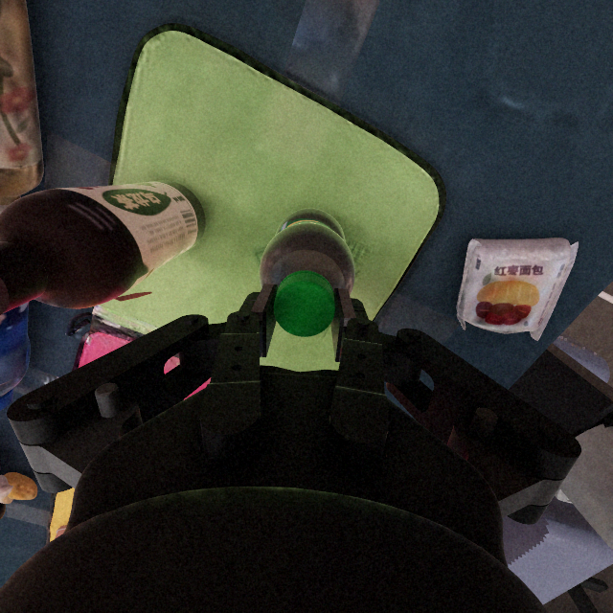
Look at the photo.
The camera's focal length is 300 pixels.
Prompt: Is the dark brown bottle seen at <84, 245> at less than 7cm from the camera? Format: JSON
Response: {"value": false}

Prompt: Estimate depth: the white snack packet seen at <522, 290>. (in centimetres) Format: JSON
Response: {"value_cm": 29.0}

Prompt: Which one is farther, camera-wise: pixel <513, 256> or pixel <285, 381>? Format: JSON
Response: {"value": "pixel <513, 256>"}

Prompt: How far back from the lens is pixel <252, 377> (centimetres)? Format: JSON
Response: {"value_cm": 7.5}

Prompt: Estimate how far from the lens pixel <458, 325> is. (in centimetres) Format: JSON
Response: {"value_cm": 33.8}

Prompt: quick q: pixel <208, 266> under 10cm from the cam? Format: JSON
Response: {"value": false}

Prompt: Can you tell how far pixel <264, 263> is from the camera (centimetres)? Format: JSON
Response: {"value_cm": 17.4}

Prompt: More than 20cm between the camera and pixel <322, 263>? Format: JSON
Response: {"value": false}

